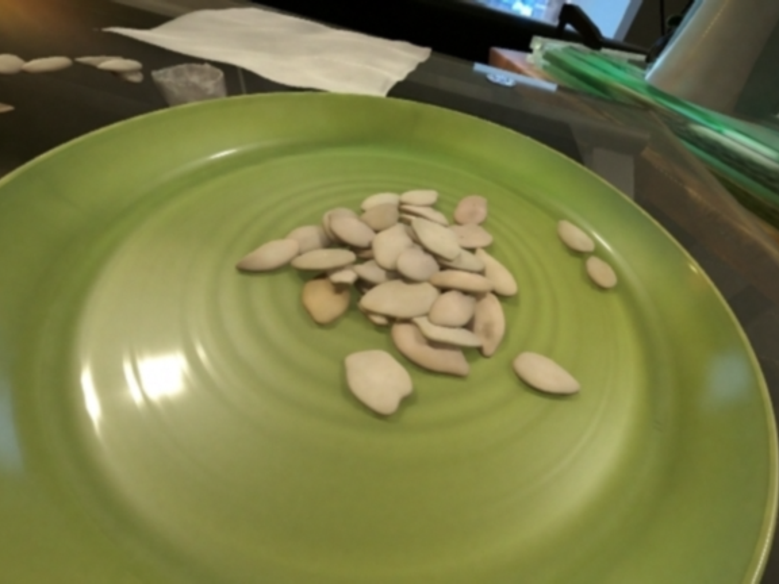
What does the pumpkin seed at (x=367, y=380) measure across? Answer: Around 16 mm.
Find which of the pumpkin seed at (x=367, y=380) and the white paper napkin lies farther from the camera. Answer: The white paper napkin.
